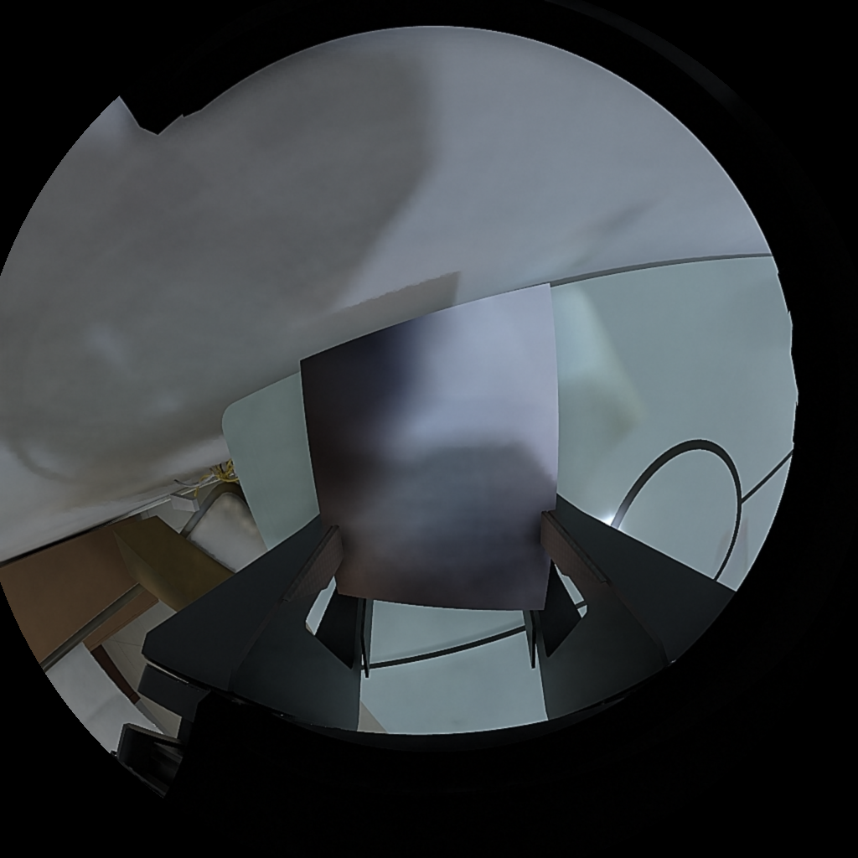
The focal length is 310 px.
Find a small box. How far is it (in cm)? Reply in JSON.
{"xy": [421, 523], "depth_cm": 7.0}
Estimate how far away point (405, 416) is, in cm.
6.8
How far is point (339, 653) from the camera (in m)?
0.07
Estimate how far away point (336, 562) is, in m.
0.07
